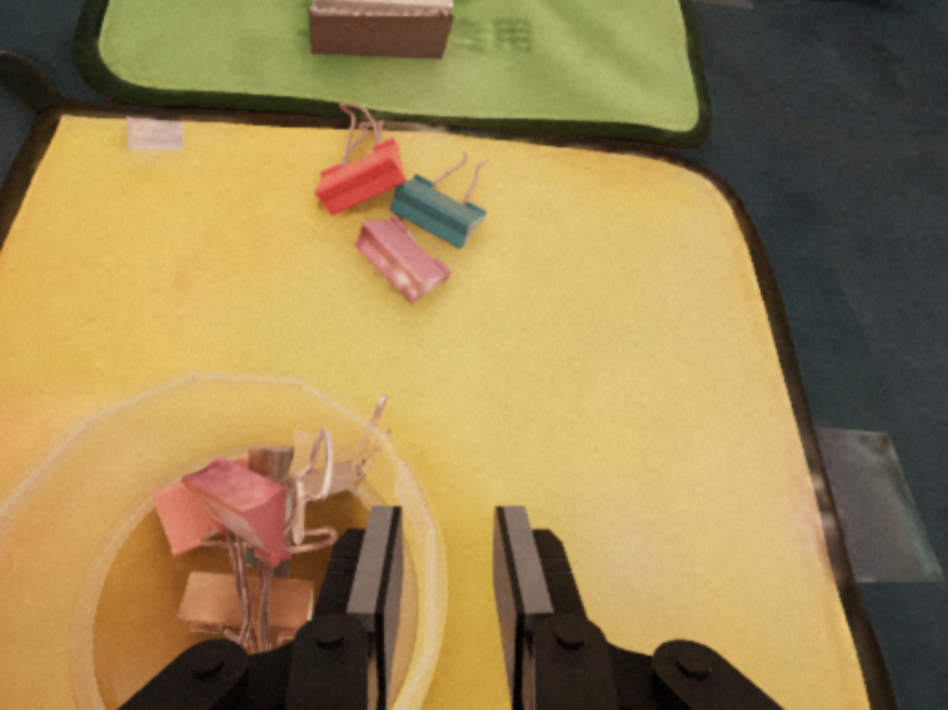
Ignoring sideways offset, the binder clip at x=208, y=601 is ahead of the fingertips along the gripper's pointing direction by 0.015 meters.
The binder clip at x=208, y=601 is positioned to the gripper's left.
To point right at the binder clip at x=208, y=601, the image-frame shift for the gripper is down.
